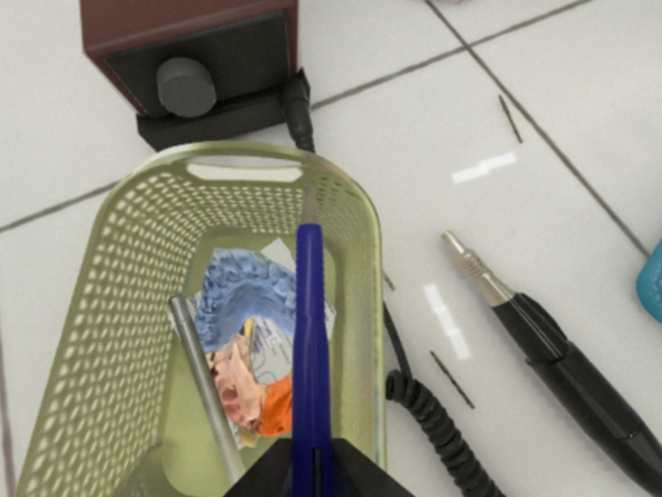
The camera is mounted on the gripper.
Prompt: Distance between the blue pen near (310,377) and point (190,94) please
(Unit: inches) No need to be exact. Format: JSON
Response: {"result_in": 7}

Prompt: Say which is nearer to the lens: the blue pen near (310,377) or point (364,328). Format: JSON
Response: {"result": "blue pen near (310,377)"}

Prompt: Does the blue dental model near (226,294) appear closer to the camera than point (244,131) in this picture? Format: JSON
Response: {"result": true}

Prompt: How far back from the lens is point (280,345) in inches? No need to be exact. Format: JSON
Response: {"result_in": 7}

Prompt: camera to point (296,137) distance pls
(Unit: inches) No need to be exact. Format: JSON
Response: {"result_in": 8}

Prompt: the camera and point (190,94) less than 3.9 inches apart? Format: JSON
Response: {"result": false}

Prompt: Not the pixel distance, the real one: how far is point (296,137) from point (280,345) in inches? No need to be exact. Format: JSON
Response: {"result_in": 6}

Prompt: Tell me the distance from the viewpoint to point (373,342). (Unit: inches) No need to be exact. Format: JSON
Response: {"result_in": 4}

